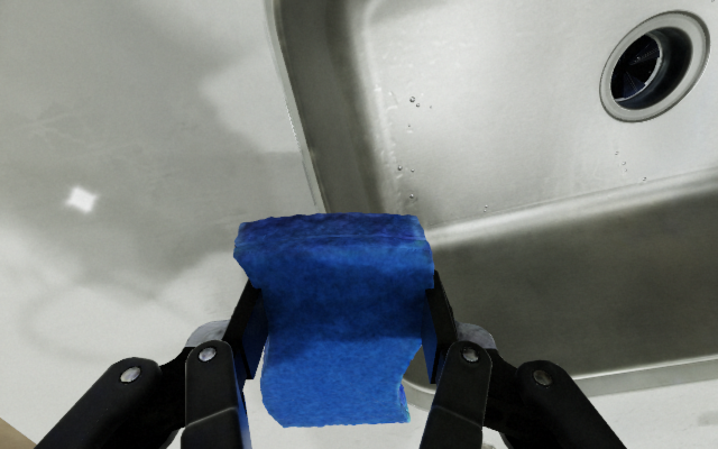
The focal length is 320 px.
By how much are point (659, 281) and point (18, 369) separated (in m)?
0.62

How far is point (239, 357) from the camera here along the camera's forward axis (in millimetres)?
101

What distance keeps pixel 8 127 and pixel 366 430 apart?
342mm

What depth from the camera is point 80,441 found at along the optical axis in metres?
0.07

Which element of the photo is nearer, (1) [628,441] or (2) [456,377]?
(2) [456,377]

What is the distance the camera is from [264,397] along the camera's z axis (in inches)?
5.85

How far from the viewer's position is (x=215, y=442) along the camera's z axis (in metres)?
0.07

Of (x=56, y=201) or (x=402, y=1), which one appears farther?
(x=402, y=1)

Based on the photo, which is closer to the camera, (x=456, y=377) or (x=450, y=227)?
(x=456, y=377)

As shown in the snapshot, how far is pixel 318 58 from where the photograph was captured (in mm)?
262

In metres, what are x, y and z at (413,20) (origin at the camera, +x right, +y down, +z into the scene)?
(0.059, -0.219, 0.349)

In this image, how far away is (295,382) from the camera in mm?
141

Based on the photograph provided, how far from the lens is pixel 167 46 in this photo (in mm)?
152

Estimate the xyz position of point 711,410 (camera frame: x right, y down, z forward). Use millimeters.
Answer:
(324, 170, 297)

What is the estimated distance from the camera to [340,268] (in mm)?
114

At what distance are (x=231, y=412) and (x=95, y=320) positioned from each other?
233 mm

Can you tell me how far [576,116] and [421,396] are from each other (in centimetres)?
38.0

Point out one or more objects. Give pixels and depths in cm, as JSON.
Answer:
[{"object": "blue sponge", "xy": [305, 267], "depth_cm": 11.4}]
